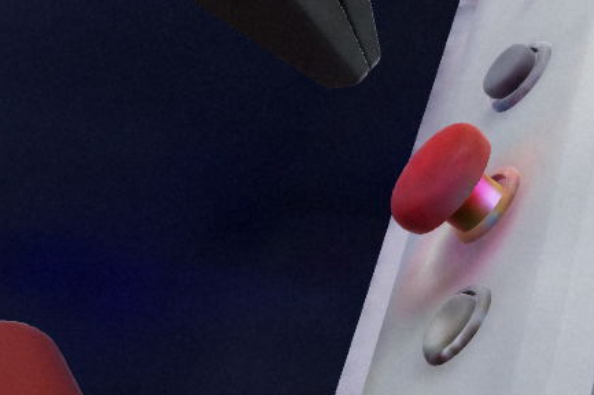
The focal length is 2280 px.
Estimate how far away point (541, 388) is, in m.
0.438
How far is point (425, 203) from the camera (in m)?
0.495
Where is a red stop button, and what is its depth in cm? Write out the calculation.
Pixel: (425, 180)
Endpoints: (404, 230), (491, 144)
Apparent size = sqrt((491 - 404)**2 + (230 - 144)**2) = 122 px
Physical size ~ 2.7 cm
Distance from the camera = focal length * physical size / apparent size = 2280 * 2.7 / 122 = 50.5 cm
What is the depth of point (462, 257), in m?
0.504
